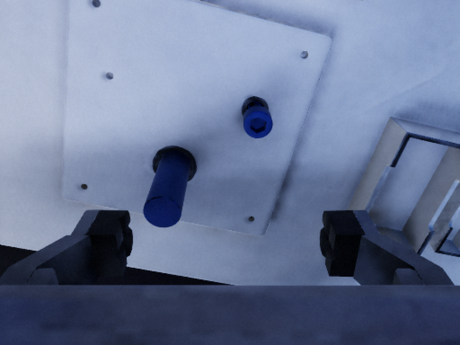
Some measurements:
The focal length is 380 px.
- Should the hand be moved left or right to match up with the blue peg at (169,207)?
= left
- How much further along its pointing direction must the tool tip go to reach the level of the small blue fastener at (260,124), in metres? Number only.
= 0.040
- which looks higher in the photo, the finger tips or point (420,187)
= point (420,187)
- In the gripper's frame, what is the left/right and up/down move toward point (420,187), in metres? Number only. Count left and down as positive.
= [-0.106, 0.021]
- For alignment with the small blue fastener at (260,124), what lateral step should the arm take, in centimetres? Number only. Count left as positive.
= -1.5
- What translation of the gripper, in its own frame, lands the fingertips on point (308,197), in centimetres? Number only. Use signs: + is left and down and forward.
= [-4.5, 2.8, 6.4]
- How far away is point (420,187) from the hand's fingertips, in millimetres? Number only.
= 126
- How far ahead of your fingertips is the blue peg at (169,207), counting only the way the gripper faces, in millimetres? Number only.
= 13
